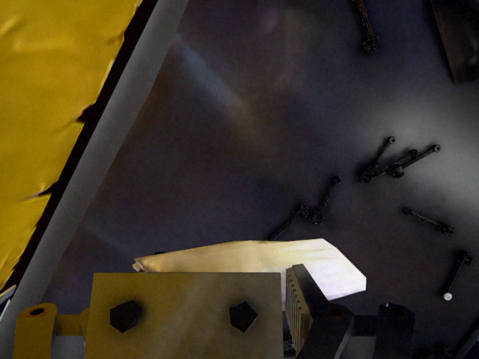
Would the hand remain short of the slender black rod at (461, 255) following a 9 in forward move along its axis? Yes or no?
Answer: no
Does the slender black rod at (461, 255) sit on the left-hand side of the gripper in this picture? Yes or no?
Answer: no
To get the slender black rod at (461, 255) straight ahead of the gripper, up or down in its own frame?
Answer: down
